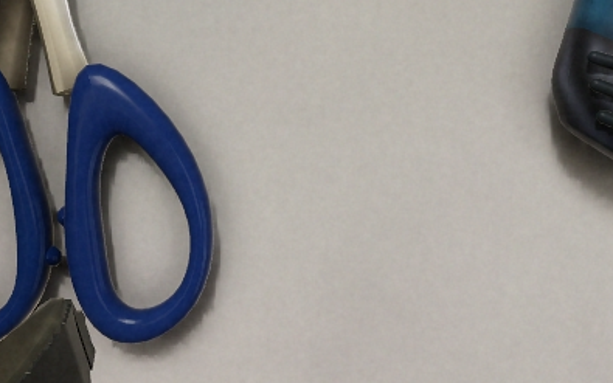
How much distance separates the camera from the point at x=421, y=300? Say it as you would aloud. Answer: seven inches
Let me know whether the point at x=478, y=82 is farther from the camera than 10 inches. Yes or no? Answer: no
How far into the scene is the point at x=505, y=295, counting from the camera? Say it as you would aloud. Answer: seven inches
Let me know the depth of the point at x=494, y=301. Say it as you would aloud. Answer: seven inches
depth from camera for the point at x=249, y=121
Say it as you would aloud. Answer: seven inches
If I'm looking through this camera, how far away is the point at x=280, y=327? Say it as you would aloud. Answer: seven inches
